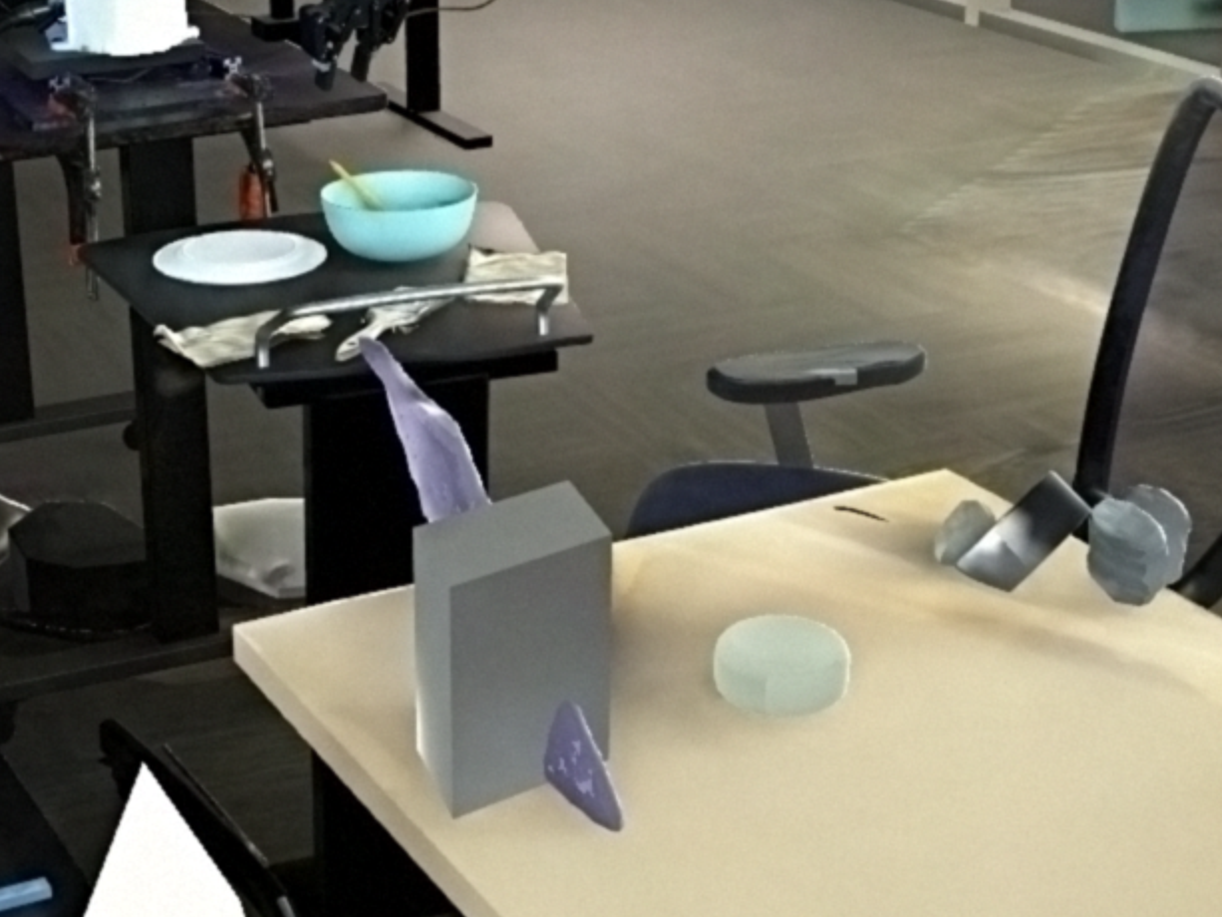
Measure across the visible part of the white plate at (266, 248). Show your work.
Physical size: about 19.1 cm
Opposite edges: (153, 258), (324, 258)
Apparent size = 324 - 153 = 171 px
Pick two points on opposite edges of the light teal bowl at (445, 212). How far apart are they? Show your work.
Physical size: about 16.1 cm
Opposite edges: (324, 216), (471, 216)
Apparent size = 471 - 324 = 147 px
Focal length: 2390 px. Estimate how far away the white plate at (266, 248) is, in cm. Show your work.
Distance = focal length * physical size / apparent size = 2390 * 19.1 / 171 = 267.0 cm
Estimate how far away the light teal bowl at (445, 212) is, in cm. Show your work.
Distance = focal length * physical size / apparent size = 2390 * 16.1 / 147 = 261.8 cm
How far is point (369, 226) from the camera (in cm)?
257.7
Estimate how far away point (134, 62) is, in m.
2.893
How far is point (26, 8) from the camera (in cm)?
295.4
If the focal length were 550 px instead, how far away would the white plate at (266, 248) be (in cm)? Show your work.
Distance = focal length * physical size / apparent size = 550 * 19.1 / 171 = 61.4 cm
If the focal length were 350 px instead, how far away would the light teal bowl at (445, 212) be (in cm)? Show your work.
Distance = focal length * physical size / apparent size = 350 * 16.1 / 147 = 38.3 cm
